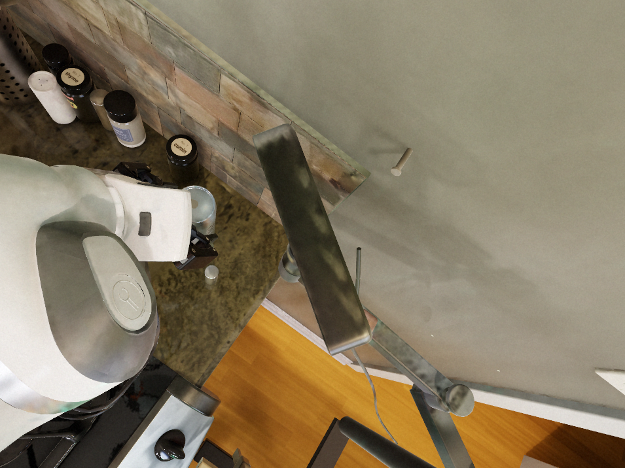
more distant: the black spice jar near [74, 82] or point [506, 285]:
black spice jar near [74, 82]
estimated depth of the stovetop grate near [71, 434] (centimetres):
47.7
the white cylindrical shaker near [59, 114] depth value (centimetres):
59.7
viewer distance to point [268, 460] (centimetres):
140.1
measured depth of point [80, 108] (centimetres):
59.4
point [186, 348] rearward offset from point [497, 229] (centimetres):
21.5
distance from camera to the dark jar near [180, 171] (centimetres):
61.0
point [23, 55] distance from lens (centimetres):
55.3
